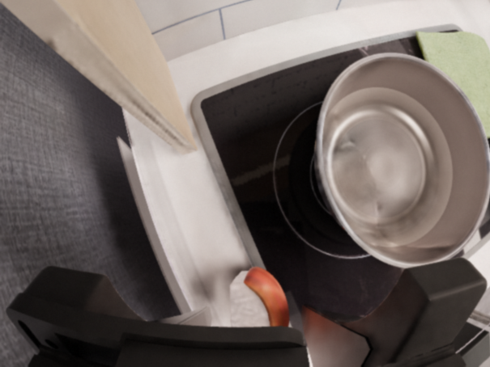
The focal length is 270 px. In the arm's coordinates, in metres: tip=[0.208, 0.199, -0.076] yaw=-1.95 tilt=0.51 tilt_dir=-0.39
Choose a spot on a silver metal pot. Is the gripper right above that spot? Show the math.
Silver metal pot: at (388, 107)
Going straight down, the gripper lands at: (256, 305)
Offset right in the picture ≈ 0.097 m
Offset up in the picture ≈ 0.130 m
Picture right, in the arm's axes = (cos(yaw), sin(yaw)) = (cos(-1.95), sin(-1.95)) = (-0.370, -0.929)
Picture up, in the arm's axes = (-sin(yaw), cos(yaw)) = (0.929, -0.370)
Move = offset right * picture right + offset up * picture up = 0.097 * (-0.370, -0.929) + 0.130 * (0.929, -0.370) = (0.085, -0.138) m
Goal = tip + move = (0.208, 0.199) + (0.085, -0.138) = (0.293, 0.061) m
Distance to move = sqrt(0.085^2 + (-0.138)^2) = 0.162 m
Lined up (within 0.02 m)? 0.162 >= 0.02, so no
